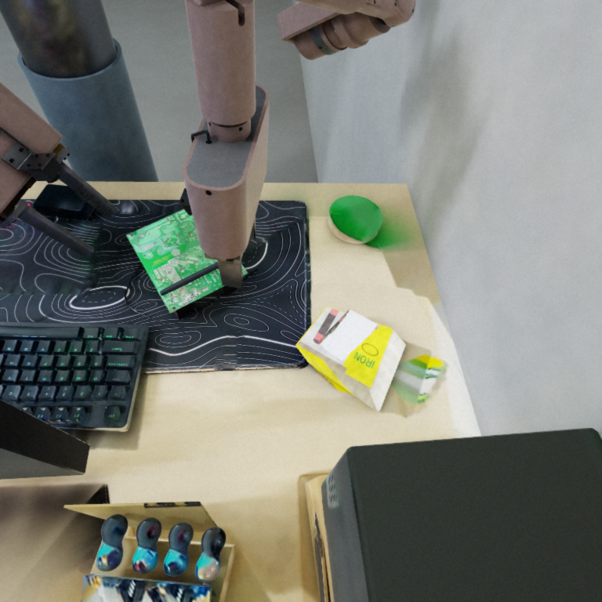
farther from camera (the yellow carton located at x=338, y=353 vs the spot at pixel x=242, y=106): yellow carton located at x=338, y=353
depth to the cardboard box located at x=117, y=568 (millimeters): 325
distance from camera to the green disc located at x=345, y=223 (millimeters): 646
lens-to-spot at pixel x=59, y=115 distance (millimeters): 757
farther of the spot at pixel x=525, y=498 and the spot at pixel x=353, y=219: spot at pixel x=353, y=219
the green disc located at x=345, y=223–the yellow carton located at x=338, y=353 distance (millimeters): 239
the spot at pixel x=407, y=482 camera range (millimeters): 246
